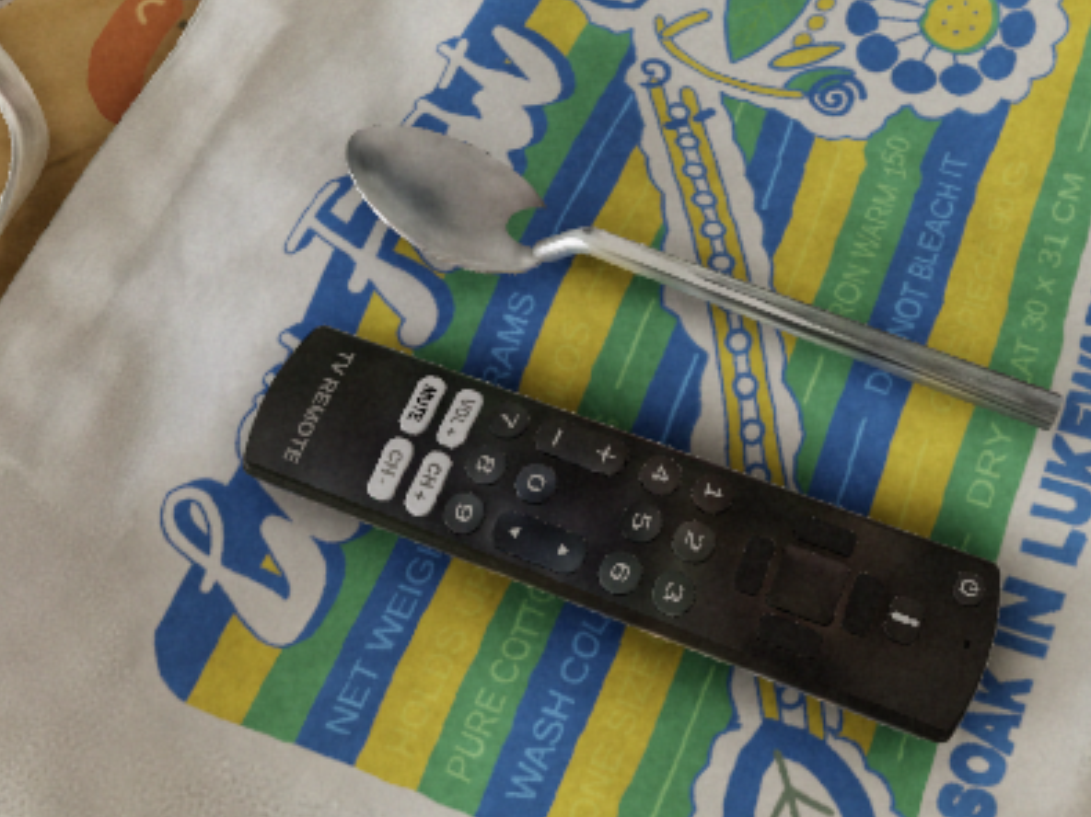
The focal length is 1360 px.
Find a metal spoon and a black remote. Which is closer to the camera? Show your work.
Metal spoon: at (415, 175), depth ≈ 30.9 cm
Black remote: at (747, 567), depth ≈ 26.3 cm
Comparison: 26.3 < 30.9
Closer: black remote
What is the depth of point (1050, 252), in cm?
30.5
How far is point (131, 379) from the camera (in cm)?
30.8
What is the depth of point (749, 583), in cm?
26.1
